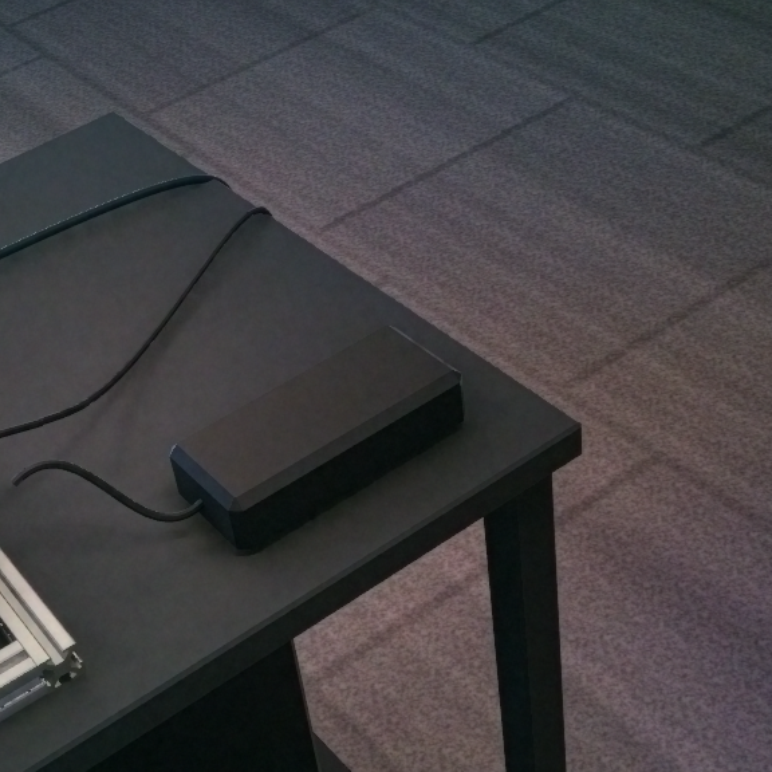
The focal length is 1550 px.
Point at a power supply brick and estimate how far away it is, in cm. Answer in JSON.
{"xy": [369, 389], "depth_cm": 75.8}
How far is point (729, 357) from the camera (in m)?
1.881
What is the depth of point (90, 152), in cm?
105.1
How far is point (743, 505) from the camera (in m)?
1.689
